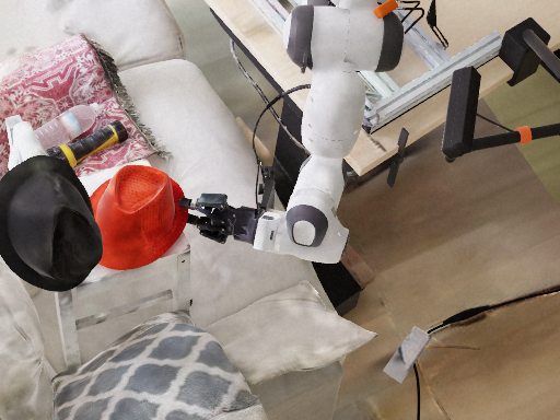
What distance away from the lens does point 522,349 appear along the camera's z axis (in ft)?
10.482

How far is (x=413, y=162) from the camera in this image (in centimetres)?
346.6

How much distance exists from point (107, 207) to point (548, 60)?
3.077 feet

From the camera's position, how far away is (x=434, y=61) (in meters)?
2.592

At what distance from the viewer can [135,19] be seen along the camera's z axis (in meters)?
3.092

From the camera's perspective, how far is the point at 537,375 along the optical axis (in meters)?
3.160

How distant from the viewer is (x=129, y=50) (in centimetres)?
305.1

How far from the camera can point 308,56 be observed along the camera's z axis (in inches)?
82.17

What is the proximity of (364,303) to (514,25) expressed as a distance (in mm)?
908

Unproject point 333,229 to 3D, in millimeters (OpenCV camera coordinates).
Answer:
(105, 38, 2355)

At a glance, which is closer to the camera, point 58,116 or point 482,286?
point 58,116

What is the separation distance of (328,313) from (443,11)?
0.749 meters

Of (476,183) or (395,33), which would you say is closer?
(395,33)

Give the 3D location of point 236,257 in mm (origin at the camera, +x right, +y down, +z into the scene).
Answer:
(-98, 108, 2695)

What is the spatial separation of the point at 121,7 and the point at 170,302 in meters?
0.869

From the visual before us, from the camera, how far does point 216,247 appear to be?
2704 millimetres

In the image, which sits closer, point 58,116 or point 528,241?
point 58,116
